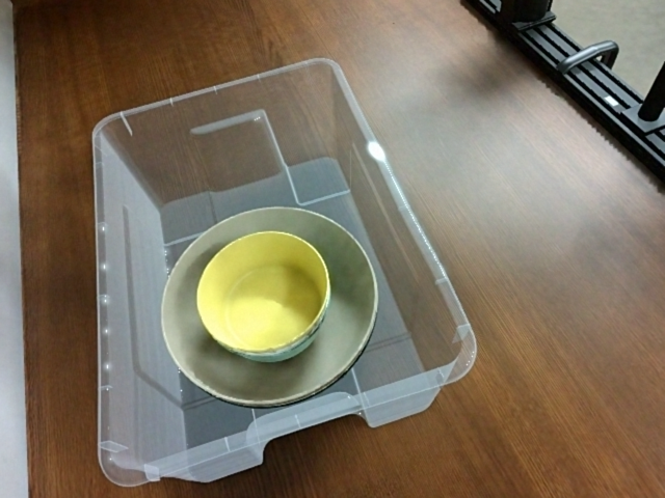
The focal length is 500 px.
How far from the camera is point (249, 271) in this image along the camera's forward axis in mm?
504

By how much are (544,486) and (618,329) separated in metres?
0.172

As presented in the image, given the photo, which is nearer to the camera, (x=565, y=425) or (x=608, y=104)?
(x=565, y=425)

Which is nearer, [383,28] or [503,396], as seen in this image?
[503,396]

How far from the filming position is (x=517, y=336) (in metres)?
0.496

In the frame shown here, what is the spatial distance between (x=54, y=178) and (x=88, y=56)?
0.928 feet

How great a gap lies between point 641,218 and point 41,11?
1.073m

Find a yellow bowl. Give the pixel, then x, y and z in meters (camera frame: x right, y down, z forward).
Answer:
(236, 306), at (-0.094, 0.056, 0.488)

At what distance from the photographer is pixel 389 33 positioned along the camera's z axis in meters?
0.796

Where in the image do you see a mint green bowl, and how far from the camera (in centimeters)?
[280,355], 43.3 centimeters

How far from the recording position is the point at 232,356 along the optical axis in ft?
1.583

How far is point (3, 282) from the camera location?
22.16 inches

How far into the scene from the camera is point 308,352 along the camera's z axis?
480 mm

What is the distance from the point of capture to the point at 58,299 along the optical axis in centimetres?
58.2

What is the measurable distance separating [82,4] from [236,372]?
2.794ft

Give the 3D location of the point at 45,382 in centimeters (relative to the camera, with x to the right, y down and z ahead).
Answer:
(-30.2, 14.0, 52.5)

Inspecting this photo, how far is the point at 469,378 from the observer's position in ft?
1.571

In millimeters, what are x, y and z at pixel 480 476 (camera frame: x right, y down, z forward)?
(128, 197, 431)

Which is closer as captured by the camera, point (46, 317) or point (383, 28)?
point (46, 317)
